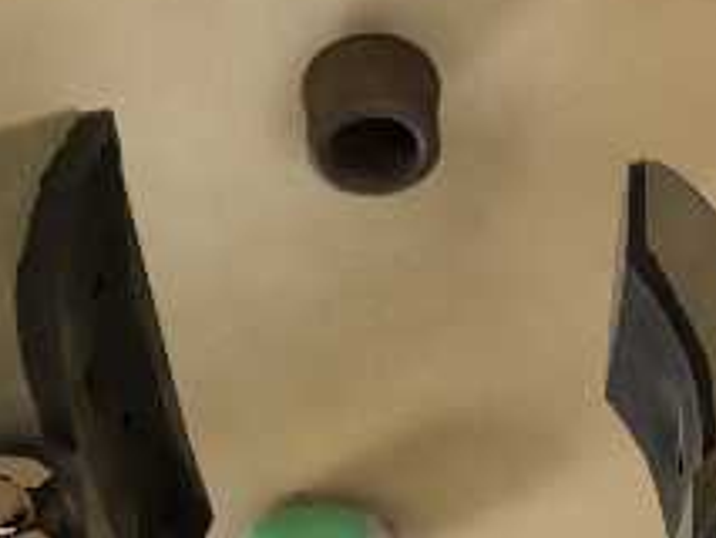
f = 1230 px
Tell me the distance from the camera to the spot at (55, 139). Answer in a sentence. -> It's 3.7 inches away.
How far does the spot at (684, 358) sit from the spot at (42, 385)? Tell me briefly. -> approx 2.0 inches
Give me the depth of the spot at (637, 364). Tell me briefly. -> 4.5 inches.
Distance of the spot at (704, 421) from the lens? Tell me briefly. -> 3.8 inches.
Let me know the depth of the spot at (684, 358). Tell me briefly. -> Somewhere near 4.0 inches.
Camera distance of the spot at (89, 253)? Answer in a sentence. -> The spot at (89, 253) sits about 3.8 inches away.
Can you estimate how far the spot at (89, 253) is from the spot at (704, 421)? Tell me briefly. -> Looks like 2.0 inches.
